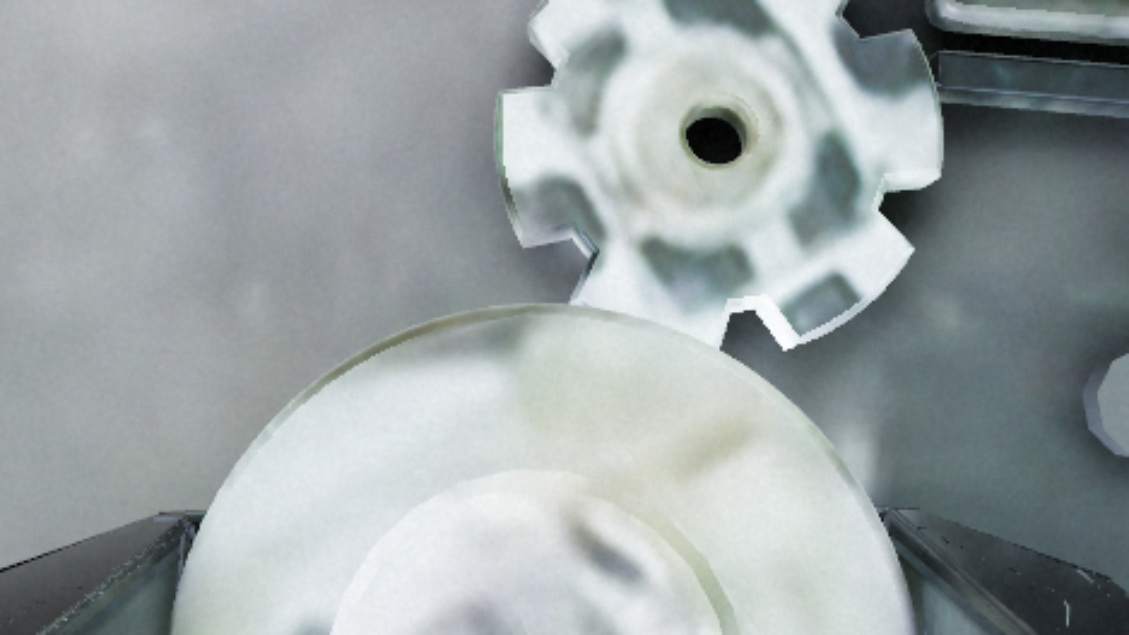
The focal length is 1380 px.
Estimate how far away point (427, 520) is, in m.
0.08
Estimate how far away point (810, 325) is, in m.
0.13
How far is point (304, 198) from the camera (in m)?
0.14
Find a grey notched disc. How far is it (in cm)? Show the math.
Position in the image: (817, 138)
Edges: (552, 79), (914, 187)
Span in pixels = sqrt((914 - 552)^2 + (187 - 79)^2) = 378 px
Actual span: about 3.6 cm
Distance = focal length * actual span / span in pixels = 1380 * 3.6 / 378 = 13.1 cm
